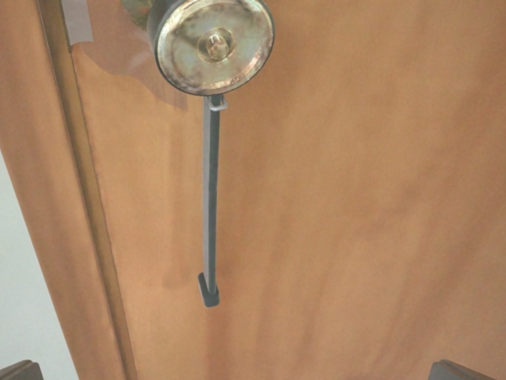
how far ahead of the gripper tips is the spot at column 36, row 204 along its axis
(Unit: cm) Digits only. Answer: 22.2
if the hand moves 20 cm straight ahead, does it still fall short of the spot at column 362, row 178 Answer: yes
Tell me the sideways distance I'd have to cover to line up with the spot at column 226, row 188. (Unit: cm) Digits only. Count left as positive. Answer: 0.7
For alignment with the spot at column 36, row 204, is a rightward move of the end effector required? Answer: no
hmm, the spot at column 362, row 178... left of my hand or right? Answer: right
Determine if the end effector, advanced 40 cm along its pointing direction, would still be short of the spot at column 226, row 188. Answer: no
